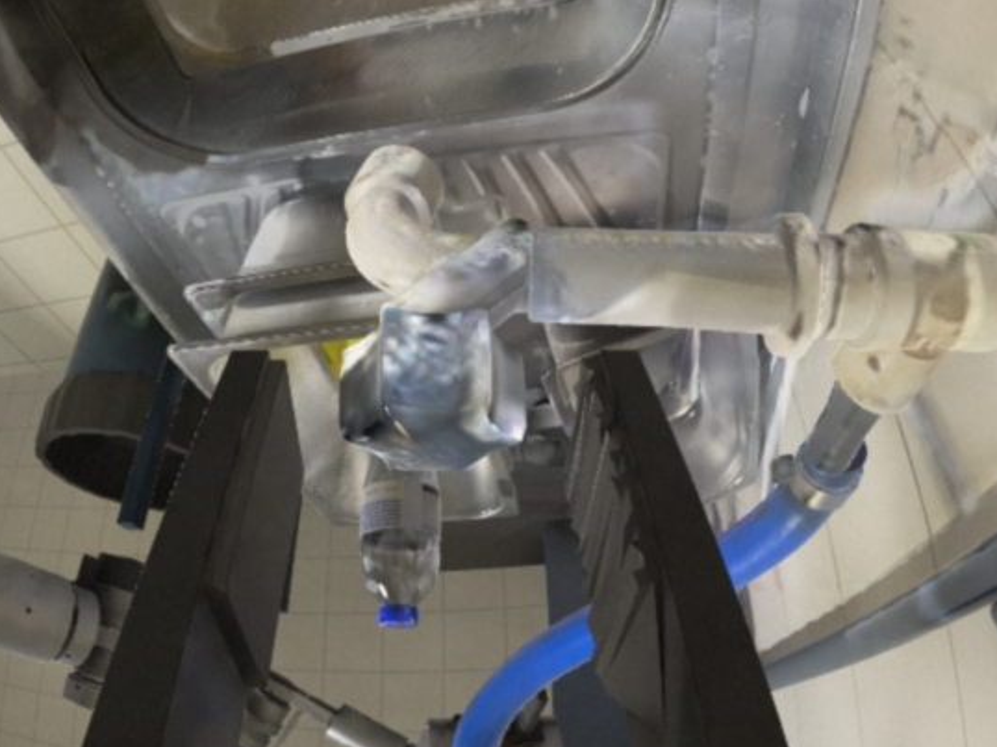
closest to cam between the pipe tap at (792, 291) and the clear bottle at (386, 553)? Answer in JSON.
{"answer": "pipe tap"}

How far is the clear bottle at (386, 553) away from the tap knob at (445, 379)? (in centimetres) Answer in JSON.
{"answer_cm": 43.1}

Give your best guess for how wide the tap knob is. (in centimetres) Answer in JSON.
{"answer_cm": 3.3}

